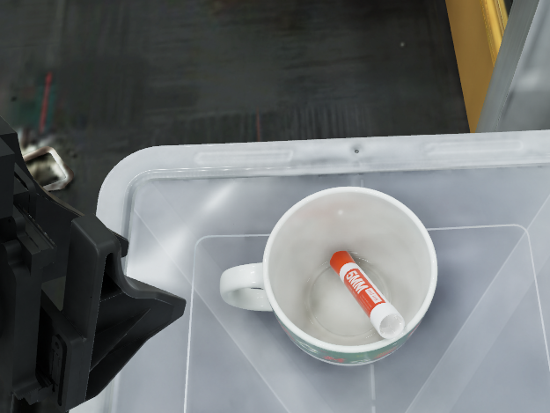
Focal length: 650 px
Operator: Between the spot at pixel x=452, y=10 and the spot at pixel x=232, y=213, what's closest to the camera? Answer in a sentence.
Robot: The spot at pixel x=232, y=213 is closer.
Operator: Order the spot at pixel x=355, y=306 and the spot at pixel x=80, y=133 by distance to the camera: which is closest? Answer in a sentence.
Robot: The spot at pixel x=355, y=306 is closest.
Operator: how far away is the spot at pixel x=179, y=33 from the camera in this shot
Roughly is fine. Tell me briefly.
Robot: Looks like 5 feet.
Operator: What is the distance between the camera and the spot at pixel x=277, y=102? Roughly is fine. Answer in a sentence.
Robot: That's 4 feet.
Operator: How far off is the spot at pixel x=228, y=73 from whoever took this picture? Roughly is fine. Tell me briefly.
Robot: 5 feet or so.
